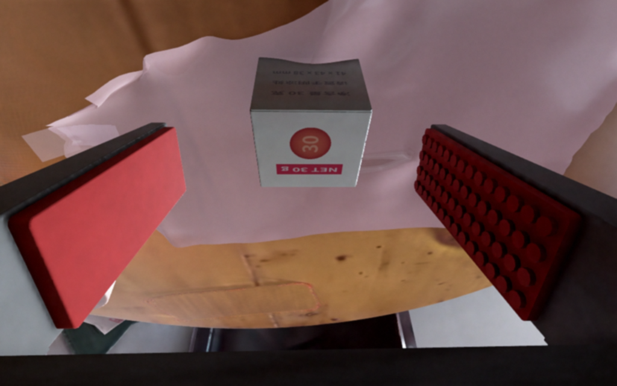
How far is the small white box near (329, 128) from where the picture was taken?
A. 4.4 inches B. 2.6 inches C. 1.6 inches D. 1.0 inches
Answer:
A.
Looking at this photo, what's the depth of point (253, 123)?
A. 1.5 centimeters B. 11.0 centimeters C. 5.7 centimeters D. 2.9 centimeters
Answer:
B.
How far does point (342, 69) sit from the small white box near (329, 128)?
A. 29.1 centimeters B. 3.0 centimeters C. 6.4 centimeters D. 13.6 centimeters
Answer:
B.
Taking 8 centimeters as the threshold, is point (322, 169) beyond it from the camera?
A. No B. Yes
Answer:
B.
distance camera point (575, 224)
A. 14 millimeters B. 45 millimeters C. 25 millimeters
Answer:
B.
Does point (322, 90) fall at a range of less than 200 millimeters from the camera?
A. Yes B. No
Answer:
A.
